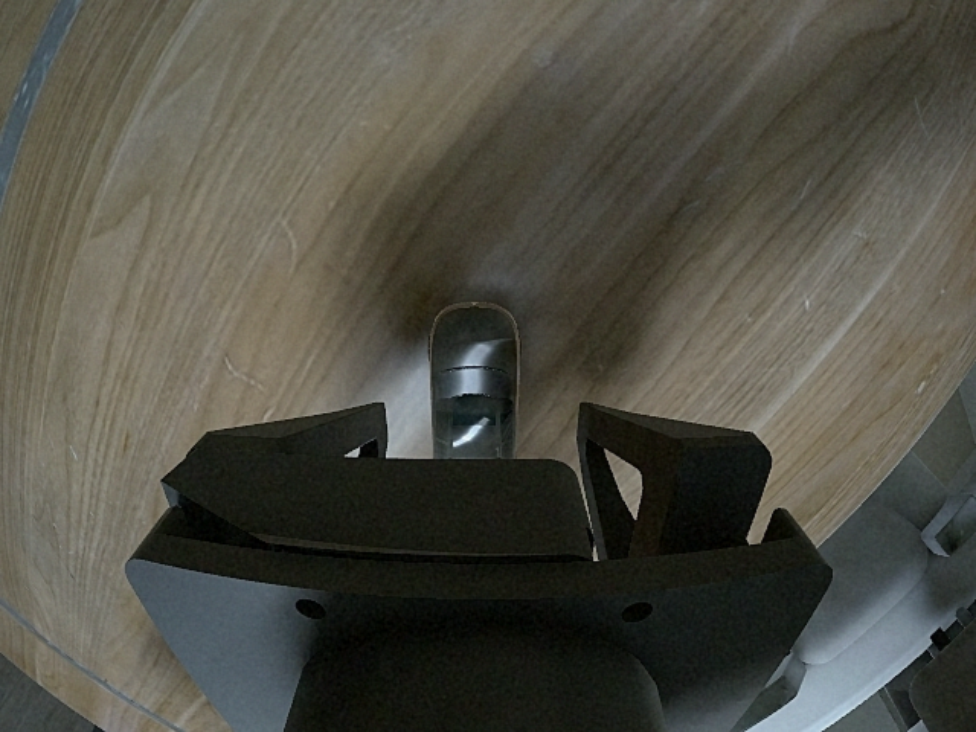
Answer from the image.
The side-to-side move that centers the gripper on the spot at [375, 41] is 1.4 inches left.
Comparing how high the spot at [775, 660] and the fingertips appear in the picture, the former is lower.
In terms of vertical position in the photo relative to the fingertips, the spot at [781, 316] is further up.
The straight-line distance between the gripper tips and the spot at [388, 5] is 5.7 inches.
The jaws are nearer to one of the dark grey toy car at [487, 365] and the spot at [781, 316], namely the dark grey toy car at [487, 365].
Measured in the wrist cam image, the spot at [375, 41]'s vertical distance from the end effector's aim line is 4.9 inches up.
